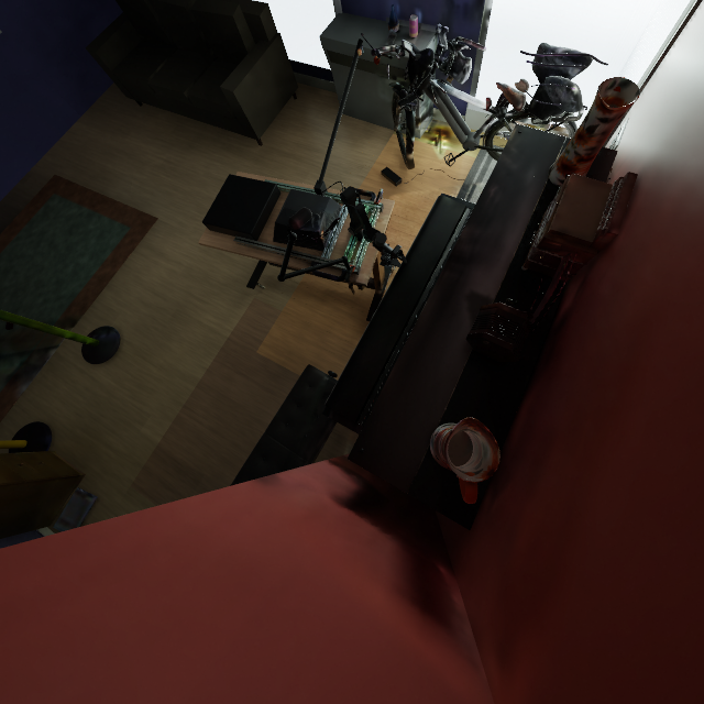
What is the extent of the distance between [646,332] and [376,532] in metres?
0.842

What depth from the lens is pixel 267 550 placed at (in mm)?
600

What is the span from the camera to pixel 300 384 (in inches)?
79.66

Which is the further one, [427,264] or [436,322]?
[427,264]

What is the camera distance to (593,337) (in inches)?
27.06

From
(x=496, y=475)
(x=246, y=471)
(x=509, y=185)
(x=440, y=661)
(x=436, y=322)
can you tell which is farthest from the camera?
(x=246, y=471)

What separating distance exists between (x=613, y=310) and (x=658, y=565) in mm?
520

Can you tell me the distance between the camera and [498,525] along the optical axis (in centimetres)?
78.3

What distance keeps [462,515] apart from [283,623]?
2.242 feet

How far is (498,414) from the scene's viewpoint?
40.03 inches

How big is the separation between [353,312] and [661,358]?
88.60 inches

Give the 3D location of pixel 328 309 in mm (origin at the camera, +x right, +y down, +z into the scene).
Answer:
(-187, -378, 2661)

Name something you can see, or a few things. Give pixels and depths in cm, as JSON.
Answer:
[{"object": "bicycle", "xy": [556, 90], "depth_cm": 178.1}, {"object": "mottled cylinder", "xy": [614, 90], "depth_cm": 88.3}, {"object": "pitcher", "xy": [471, 447], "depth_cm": 100.0}, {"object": "black piano key lid", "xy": [363, 385], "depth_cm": 160.1}, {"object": "dark brown box", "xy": [579, 229], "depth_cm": 87.6}, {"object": "flat black box", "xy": [253, 207], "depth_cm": 199.4}]

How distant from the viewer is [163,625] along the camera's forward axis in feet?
1.217

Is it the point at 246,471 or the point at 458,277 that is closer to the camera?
the point at 458,277

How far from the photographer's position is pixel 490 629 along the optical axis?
613mm

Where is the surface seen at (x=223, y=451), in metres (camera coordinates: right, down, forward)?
(-0.949, 0.724, 2.533)

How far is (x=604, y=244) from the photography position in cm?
84.8
